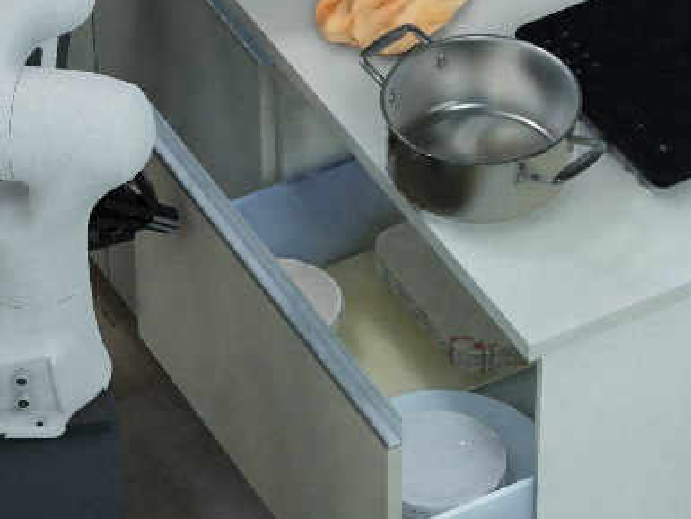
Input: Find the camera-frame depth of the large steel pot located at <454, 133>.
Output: 4.44 meters
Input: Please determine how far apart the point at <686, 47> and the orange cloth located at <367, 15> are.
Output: 0.36 meters
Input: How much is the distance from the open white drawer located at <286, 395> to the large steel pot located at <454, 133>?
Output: 0.34 meters
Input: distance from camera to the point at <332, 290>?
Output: 4.74 meters
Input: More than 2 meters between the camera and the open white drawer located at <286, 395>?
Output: Yes
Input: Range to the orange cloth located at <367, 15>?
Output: 4.55 meters
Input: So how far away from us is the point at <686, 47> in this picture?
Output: 4.49 meters
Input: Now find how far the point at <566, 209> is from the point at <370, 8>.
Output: 0.36 meters
